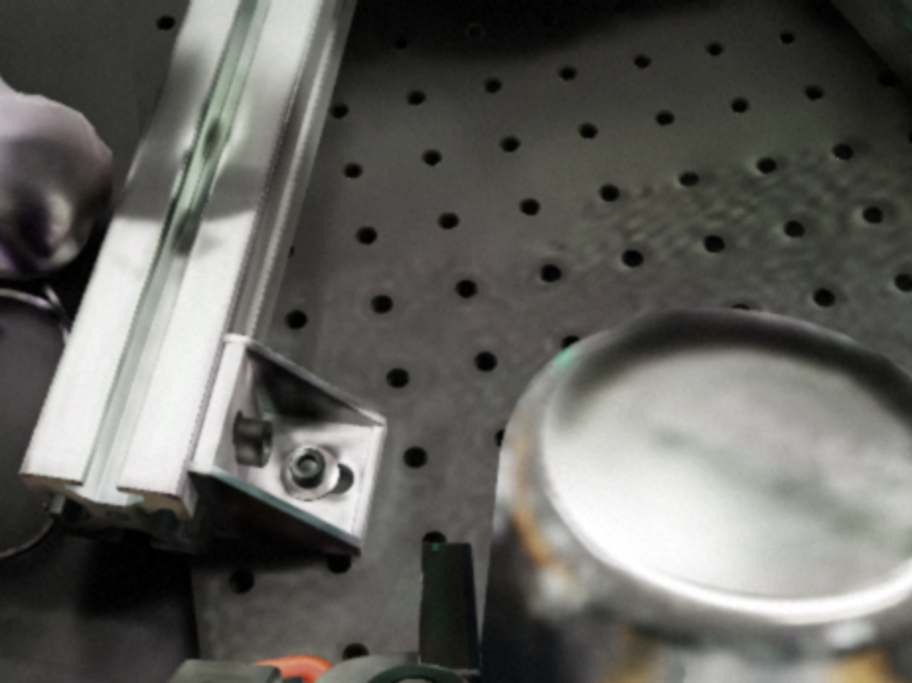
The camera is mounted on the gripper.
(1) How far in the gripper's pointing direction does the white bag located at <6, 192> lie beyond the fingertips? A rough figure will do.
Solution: Approx. 19 centimeters.
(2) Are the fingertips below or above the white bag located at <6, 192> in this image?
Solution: The fingertips appear below the white bag located at <6, 192> in the image.
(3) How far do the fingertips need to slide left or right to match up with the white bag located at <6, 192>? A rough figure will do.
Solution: I'd say 16 centimeters to the left.
